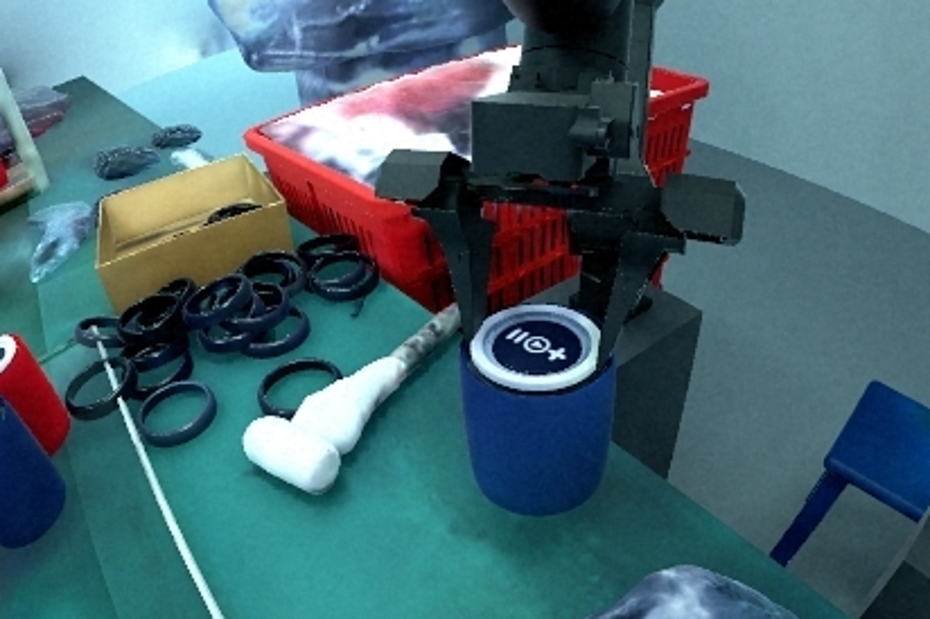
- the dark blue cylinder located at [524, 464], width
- 8.1 cm
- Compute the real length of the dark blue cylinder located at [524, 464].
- 12.4 cm
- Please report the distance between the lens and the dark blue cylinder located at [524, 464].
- 33.1 cm
